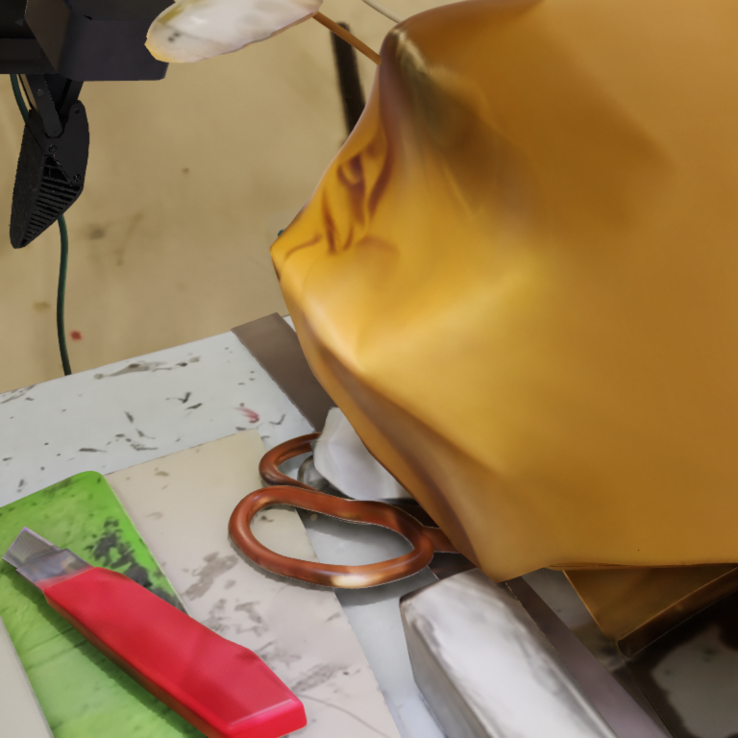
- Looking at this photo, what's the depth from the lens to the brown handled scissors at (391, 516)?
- The brown handled scissors at (391, 516) lie at roughly 20.2 inches from the camera.
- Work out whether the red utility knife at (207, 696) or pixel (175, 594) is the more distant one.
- Of the red utility knife at (207, 696) and pixel (175, 594), the more distant from the viewpoint is pixel (175, 594).
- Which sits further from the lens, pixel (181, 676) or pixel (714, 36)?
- Given pixel (714, 36) and pixel (181, 676), the farther one from the lens is pixel (181, 676).
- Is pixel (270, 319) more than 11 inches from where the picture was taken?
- yes
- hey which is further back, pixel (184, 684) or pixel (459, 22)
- Of pixel (184, 684) and pixel (459, 22), the more distant from the viewpoint is pixel (184, 684).
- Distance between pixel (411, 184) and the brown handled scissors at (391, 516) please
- Pixel (411, 184) and the brown handled scissors at (391, 516) are 6.8 inches apart.
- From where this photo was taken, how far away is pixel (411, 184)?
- The distance from the camera to pixel (411, 184) is 15.5 inches.
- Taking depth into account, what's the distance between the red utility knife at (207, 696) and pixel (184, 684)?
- The Euclidean distance from the red utility knife at (207, 696) to pixel (184, 684) measures 0.4 inches.
